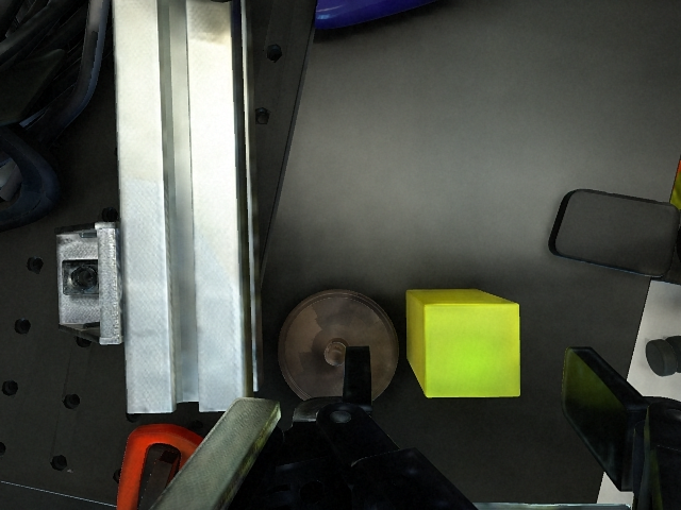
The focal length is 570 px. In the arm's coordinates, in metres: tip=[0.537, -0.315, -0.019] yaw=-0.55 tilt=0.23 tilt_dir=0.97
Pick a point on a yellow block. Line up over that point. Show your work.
Yellow block: at (458, 344)
Going straight down, the gripper lands at: (459, 361)
Offset right in the image ≈ -0.001 m
Offset up in the image ≈ 0.005 m
Image right, in the arm's axes = (cos(yaw), sin(yaw)) = (cos(-0.55), sin(-0.55)) = (0.853, -0.523)
Image up, in the arm's axes = (-sin(yaw), cos(yaw)) = (0.523, 0.853)
Move = offset right * image right + offset up * image up = -0.001 * (0.853, -0.523) + 0.005 * (0.523, 0.853) = (0.002, 0.005) m
Goal = tip + move = (0.537, -0.315) + (0.002, 0.005) = (0.539, -0.310) m
Distance to move = sqrt(0.002^2 + 0.005^2) = 0.005 m
Lined up before moving (within 0.02 m)? 0.005 < 0.02, so yes
